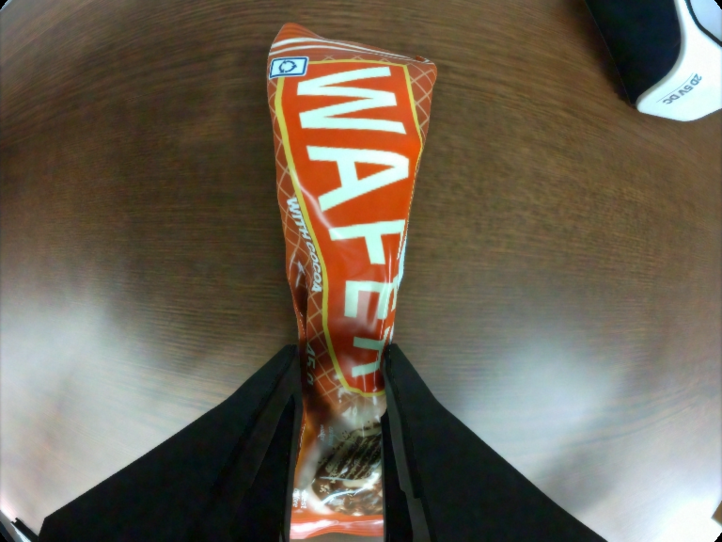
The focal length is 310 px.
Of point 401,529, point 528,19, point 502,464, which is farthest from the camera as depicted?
point 528,19

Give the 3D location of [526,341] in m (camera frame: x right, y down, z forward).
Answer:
(0.069, 0.029, 0.113)

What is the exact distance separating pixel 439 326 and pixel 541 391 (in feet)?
0.203

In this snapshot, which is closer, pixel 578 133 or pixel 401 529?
pixel 401 529

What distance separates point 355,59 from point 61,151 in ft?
0.553

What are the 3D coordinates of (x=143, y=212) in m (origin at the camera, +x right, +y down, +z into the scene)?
(-0.093, -0.025, 0.106)

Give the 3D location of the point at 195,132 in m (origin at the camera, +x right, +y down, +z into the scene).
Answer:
(-0.068, -0.057, 0.104)

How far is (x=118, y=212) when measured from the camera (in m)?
0.106

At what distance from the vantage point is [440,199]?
0.355ft

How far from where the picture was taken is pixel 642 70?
80 millimetres

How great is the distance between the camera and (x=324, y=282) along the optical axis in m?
0.077

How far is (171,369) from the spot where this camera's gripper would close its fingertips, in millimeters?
80

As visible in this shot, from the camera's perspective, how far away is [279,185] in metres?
0.070

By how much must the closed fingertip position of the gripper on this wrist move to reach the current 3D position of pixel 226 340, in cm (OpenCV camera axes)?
(-4.7, -0.1, 1.9)

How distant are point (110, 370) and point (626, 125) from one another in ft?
0.963

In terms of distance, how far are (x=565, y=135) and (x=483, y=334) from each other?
0.096 meters

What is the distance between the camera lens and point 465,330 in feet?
0.367

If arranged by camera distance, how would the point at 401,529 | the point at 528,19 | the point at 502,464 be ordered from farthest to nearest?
the point at 528,19
the point at 401,529
the point at 502,464

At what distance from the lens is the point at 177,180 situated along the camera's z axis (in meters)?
0.106

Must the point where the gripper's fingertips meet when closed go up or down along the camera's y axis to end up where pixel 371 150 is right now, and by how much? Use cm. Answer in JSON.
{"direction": "up", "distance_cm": 5.5}

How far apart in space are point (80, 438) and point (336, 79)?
0.235 m

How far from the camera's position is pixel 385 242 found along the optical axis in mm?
67

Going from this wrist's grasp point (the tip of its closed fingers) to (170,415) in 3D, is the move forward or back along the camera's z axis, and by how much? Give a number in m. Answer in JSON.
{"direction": "forward", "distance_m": 0.021}

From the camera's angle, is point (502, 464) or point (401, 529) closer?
point (502, 464)

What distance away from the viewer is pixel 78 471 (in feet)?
0.384

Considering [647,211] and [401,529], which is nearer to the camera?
[401,529]

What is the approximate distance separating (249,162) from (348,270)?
6.6 cm
